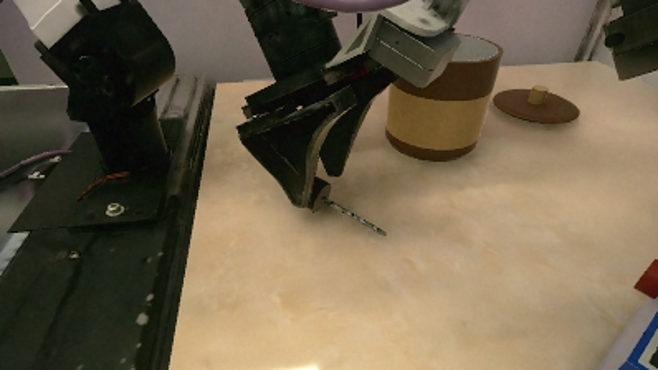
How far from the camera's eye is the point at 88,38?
0.29 m

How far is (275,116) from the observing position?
0.860 ft

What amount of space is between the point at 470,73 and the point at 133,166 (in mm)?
341

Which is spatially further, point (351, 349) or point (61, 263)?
point (61, 263)

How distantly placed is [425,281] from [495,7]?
1.965 ft

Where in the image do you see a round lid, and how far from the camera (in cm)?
[531, 101], 53.3 cm

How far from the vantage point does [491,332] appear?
0.819ft

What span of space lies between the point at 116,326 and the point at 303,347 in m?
0.13

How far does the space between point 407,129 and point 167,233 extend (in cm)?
26.7

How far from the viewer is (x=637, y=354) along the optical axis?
0.473ft

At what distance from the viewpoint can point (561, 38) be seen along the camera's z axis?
737 mm

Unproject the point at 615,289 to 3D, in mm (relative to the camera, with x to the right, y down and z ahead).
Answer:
(219, 81, 280)

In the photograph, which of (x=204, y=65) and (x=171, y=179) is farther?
(x=204, y=65)

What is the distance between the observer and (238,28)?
0.63 metres

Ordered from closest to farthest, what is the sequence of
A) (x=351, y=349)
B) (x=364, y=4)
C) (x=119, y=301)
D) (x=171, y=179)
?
1. (x=364, y=4)
2. (x=351, y=349)
3. (x=119, y=301)
4. (x=171, y=179)

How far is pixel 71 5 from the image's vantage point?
0.28m

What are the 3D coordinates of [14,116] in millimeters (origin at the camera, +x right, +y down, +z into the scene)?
(-419, -90, 506)

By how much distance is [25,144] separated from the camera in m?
0.45
